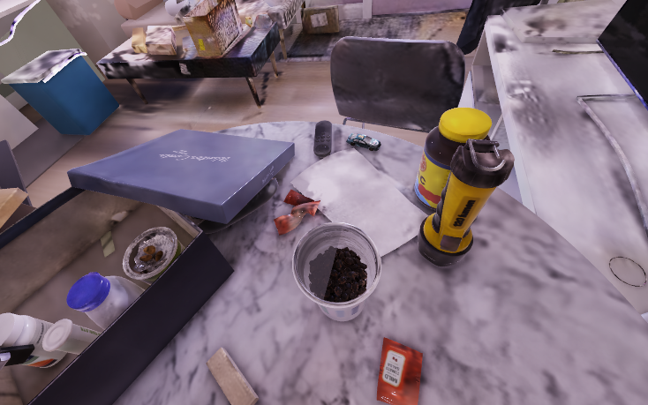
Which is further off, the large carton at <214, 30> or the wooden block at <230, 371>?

the large carton

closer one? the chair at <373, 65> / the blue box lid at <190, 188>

the blue box lid

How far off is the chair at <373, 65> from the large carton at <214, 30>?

49.6 inches

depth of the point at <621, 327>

14.9 inches

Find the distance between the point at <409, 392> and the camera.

13.7 inches

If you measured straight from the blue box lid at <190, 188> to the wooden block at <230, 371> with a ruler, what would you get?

9.7 inches

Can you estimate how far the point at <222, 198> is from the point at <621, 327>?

19.9 inches

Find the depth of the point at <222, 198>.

14.2 inches

